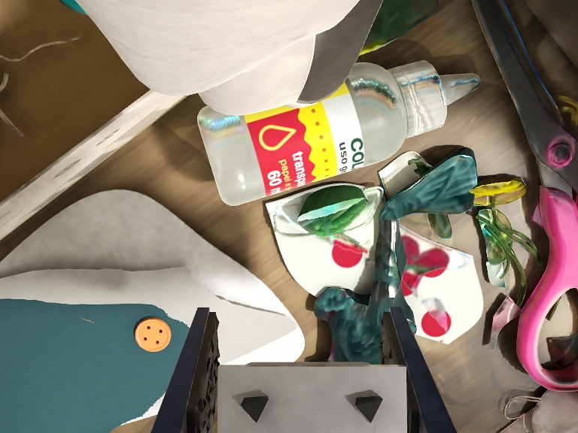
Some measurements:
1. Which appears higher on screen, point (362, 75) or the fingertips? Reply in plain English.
In the image, point (362, 75) appears higher than the fingertips.
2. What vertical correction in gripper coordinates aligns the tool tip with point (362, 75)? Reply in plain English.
Go 0.075 m up.
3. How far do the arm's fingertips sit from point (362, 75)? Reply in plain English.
Distance from the fingertips to point (362, 75): 0.094 m.
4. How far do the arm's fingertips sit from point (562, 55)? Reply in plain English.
Distance from the fingertips to point (562, 55): 0.153 m.
